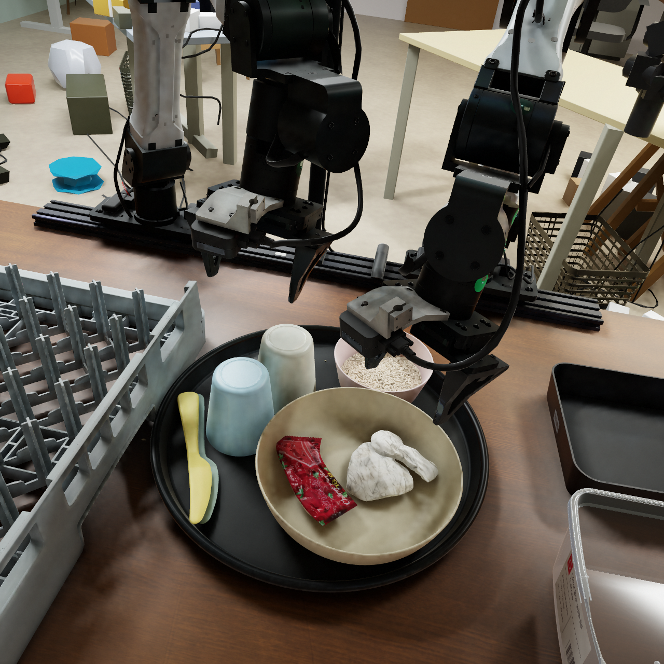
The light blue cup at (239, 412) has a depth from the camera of 58 centimeters.
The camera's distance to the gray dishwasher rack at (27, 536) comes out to 51 centimeters.
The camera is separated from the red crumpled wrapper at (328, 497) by 55 centimeters.
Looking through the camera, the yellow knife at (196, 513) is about 54 centimeters away.
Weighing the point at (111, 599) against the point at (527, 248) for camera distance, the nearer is the point at (111, 599).
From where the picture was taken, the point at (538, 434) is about 69 centimeters away.
